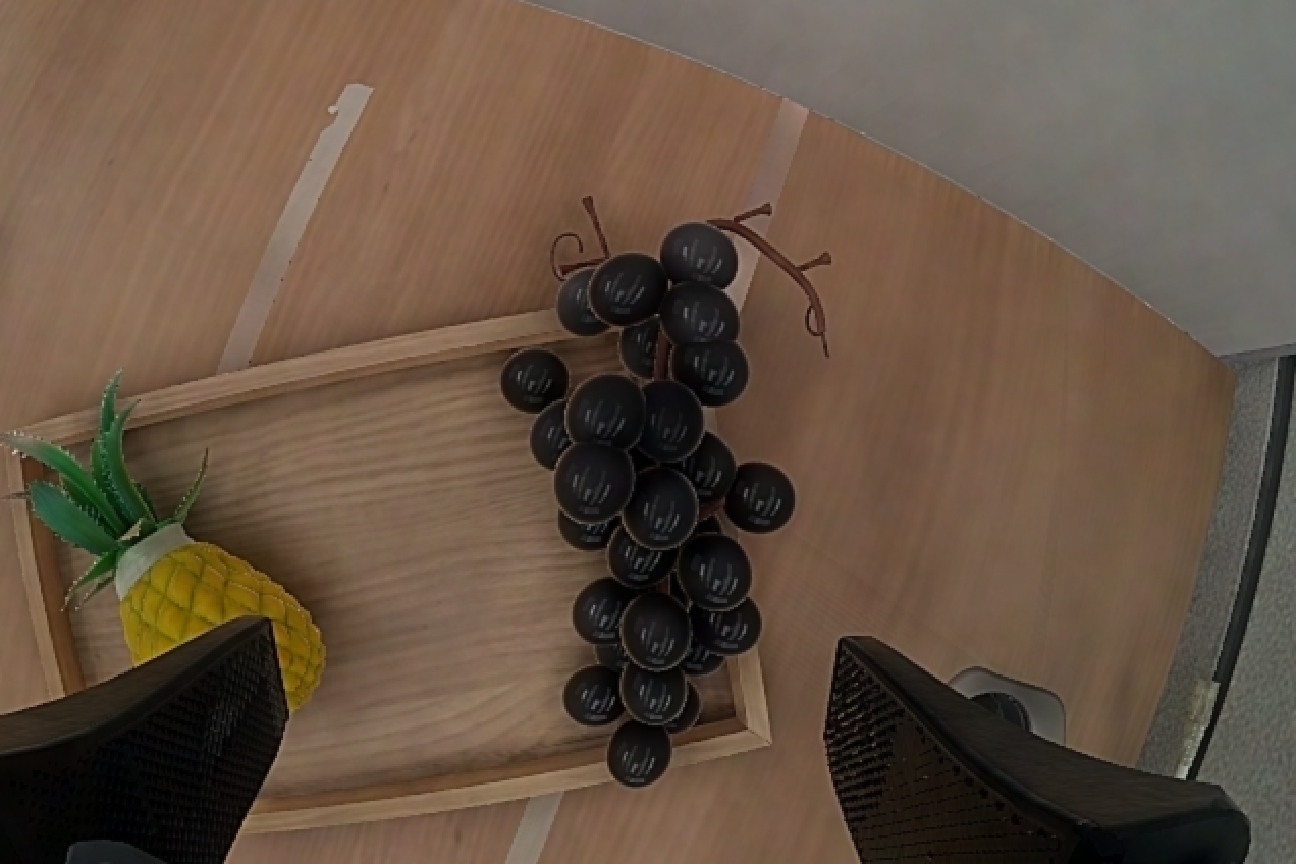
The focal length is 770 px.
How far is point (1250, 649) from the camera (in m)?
0.258
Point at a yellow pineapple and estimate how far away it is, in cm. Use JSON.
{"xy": [141, 555], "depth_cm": 20.7}
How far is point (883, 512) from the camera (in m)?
0.283
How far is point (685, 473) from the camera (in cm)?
21.2
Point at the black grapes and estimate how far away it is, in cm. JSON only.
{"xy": [649, 526], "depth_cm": 19.4}
